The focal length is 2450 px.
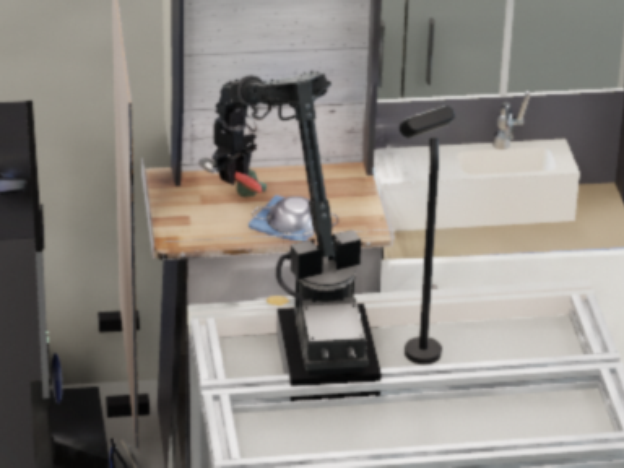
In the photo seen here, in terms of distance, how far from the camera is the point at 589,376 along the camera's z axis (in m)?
3.821

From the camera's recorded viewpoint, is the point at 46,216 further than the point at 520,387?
Yes

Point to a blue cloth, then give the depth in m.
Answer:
(260,228), 4.092 m

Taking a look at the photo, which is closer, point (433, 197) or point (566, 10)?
point (433, 197)

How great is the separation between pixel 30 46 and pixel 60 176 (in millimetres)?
563

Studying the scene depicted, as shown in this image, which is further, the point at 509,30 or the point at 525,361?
the point at 509,30

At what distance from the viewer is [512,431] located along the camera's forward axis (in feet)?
12.284

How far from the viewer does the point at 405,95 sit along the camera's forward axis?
4876mm

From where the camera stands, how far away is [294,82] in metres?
3.736

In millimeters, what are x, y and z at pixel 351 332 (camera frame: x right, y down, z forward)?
(61, 150, 3739)

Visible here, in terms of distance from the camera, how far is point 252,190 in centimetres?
409.2

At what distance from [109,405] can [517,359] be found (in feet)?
3.177

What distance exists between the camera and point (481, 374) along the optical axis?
12.451 feet

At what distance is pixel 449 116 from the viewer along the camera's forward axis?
12.167ft

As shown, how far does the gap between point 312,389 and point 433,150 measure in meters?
0.411

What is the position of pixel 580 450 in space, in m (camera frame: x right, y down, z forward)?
(0.400, 0.323, 3.646)

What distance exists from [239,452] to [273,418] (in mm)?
98

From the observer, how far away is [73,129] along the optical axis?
534.7cm
